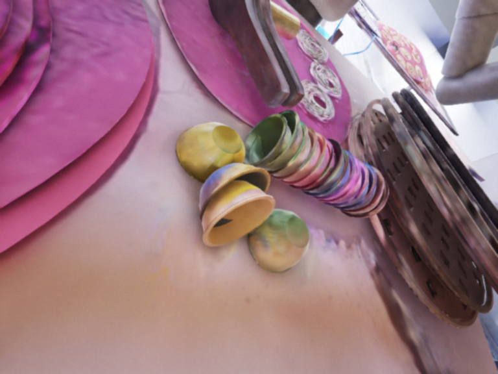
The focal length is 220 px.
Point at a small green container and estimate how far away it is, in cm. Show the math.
Location: (285, 241)
Opposite edges: (256, 262), (302, 220)
Size in the image = √((302 − 256)² + (262 − 220)²) = 62 px
True size ≈ 5.3 cm
Distance = focal length × true size / size in the image = 220 × 5.3 / 62 = 18.8 cm
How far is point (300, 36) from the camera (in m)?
0.401
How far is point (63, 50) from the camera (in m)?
0.154
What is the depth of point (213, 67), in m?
0.243
